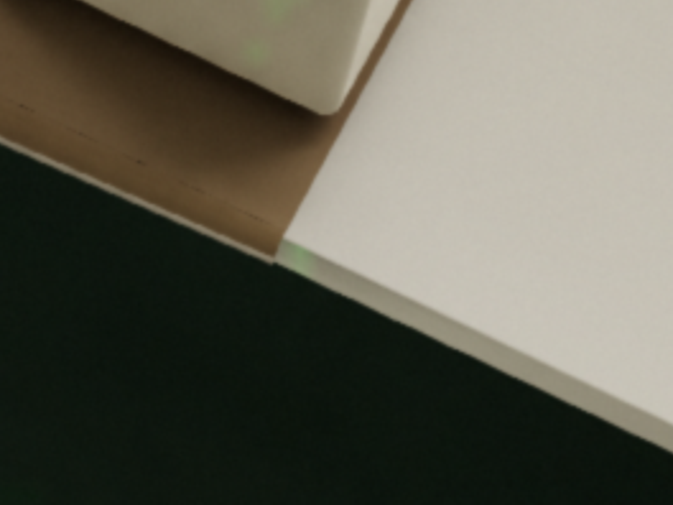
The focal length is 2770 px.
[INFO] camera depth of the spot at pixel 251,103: 4 feet
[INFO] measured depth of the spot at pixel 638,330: 4 feet
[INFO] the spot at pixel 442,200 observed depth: 4 feet
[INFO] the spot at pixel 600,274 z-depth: 4 feet
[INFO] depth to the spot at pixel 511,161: 4 feet
